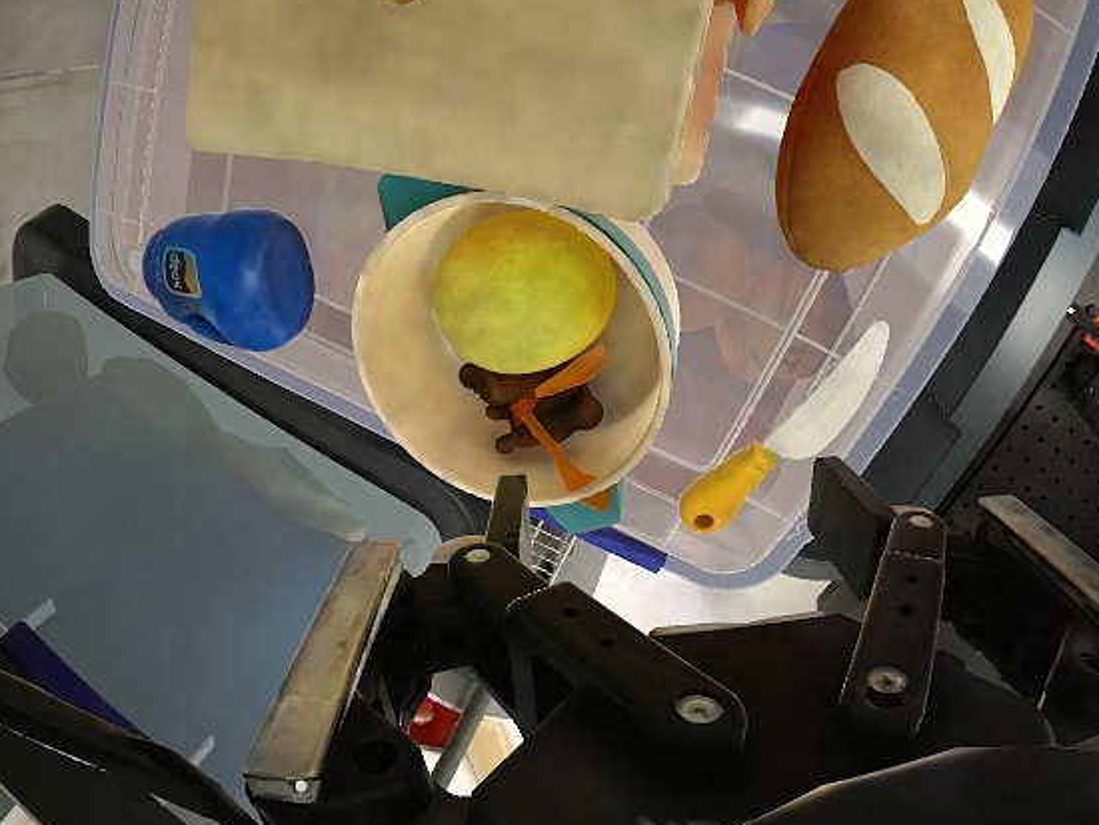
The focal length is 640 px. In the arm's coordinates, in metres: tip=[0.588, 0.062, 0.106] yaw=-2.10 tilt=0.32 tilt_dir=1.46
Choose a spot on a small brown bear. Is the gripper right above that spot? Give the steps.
Small brown bear: pixel (544, 416)
Spot straight below the gripper: (701, 350)
Error right in the image ≈ -0.063 m
Error up in the image ≈ -0.024 m
Image right, in the arm's axes = (cos(yaw), sin(yaw)) = (cos(-2.10), sin(-2.10)) = (-0.505, -0.863)
Image up, in the arm's axes = (-sin(yaw), cos(yaw)) = (0.863, -0.505)
Move = error right × image right + error up × image up = -0.063 × (-0.505, -0.863) + (-0.024) × (0.863, -0.505) = (0.011, 0.066) m
Goal = tip + move = (0.588, 0.062) + (0.011, 0.066) = (0.599, 0.128) m
Length of the move = √(0.011² + 0.066²) = 0.067 m
Lined up (within 0.02 m)? 0.067 ≥ 0.02, so no
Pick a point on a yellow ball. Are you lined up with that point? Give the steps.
Yellow ball: pixel (506, 318)
Spot straight below the gripper: (701, 350)
Error right in the image ≈ -0.060 m
Error up in the image ≈ 0.032 m
Image right, in the arm's axes = (cos(yaw), sin(yaw)) = (cos(-2.10), sin(-2.10)) = (-0.505, -0.863)
Image up, in the arm's axes = (-sin(yaw), cos(yaw)) = (0.863, -0.505)
Move = error right × image right + error up × image up = -0.060 × (-0.505, -0.863) + 0.032 × (0.863, -0.505) = (0.058, 0.036) m
Goal = tip + move = (0.588, 0.062) + (0.058, 0.036) = (0.646, 0.098) m
Length of the move = √(0.058² + 0.036²) = 0.068 m
Lined up (within 0.02 m)? 0.068 ≥ 0.02, so no
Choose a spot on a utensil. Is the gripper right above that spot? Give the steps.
Utensil: pixel (830, 410)
Spot straight below the gripper: (701, 350)
Error right in the image ≈ 0.058 m
Error up in the image ≈ -0.022 m
Image right, in the arm's axes = (cos(yaw), sin(yaw)) = (cos(-2.10), sin(-2.10)) = (-0.505, -0.863)
Image up, in the arm's axes = (-sin(yaw), cos(yaw)) = (0.863, -0.505)
Move = error right × image right + error up × image up = 0.058 × (-0.505, -0.863) + (-0.022) × (0.863, -0.505) = (-0.048, -0.039) m
Goal = tip + move = (0.588, 0.062) + (-0.048, -0.039) = (0.540, 0.023) m
Length of the move = √((-0.048)² + (-0.039)²) = 0.062 m
Lined up (within 0.02 m)? 0.062 ≥ 0.02, so no
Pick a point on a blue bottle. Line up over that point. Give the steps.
Blue bottle: pixel (222, 266)
Spot straight below the gripper: (701, 350)
Error right in the image ≈ -0.204 m
Error up in the image ≈ 0.051 m
Image right, in the arm's axes = (cos(yaw), sin(yaw)) = (cos(-2.10), sin(-2.10)) = (-0.505, -0.863)
Image up, in the arm's axes = (-sin(yaw), cos(yaw)) = (0.863, -0.505)
Move = error right × image right + error up × image up = -0.204 × (-0.505, -0.863) + 0.051 × (0.863, -0.505) = (0.147, 0.150) m
Goal = tip + move = (0.588, 0.062) + (0.147, 0.150) = (0.735, 0.212) m
Length of the move = √(0.147² + 0.150²) = 0.210 m
Lined up already (within 0.02 m)? 0.210 ≥ 0.02, so no
